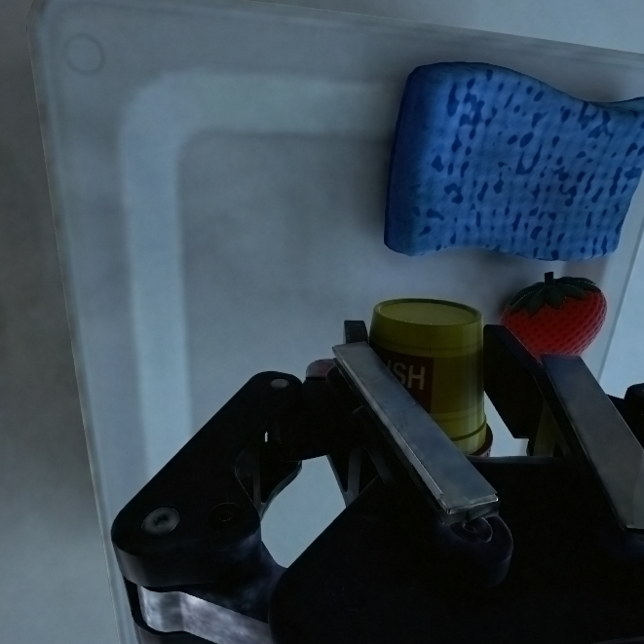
Does the spot at x=173, y=239 fall at a range of less than 31 cm from the camera?
a: No
b: Yes
Answer: b
is the spot at x=216, y=361 further away than 40 cm from cam
a: Yes
b: No
Answer: b
Distance from camera to the spot at x=506, y=191: does it exceed 30 cm?
a: Yes
b: No
Answer: b
What's farther from the viewpoint: the spot at x=418, y=246 or the spot at x=6, y=549?
a: the spot at x=6, y=549
b: the spot at x=418, y=246
Answer: a
How far from the camera would you say the spot at x=464, y=76 is?
a: 9.7 cm
b: 15.1 cm
c: 23.5 cm
Answer: b
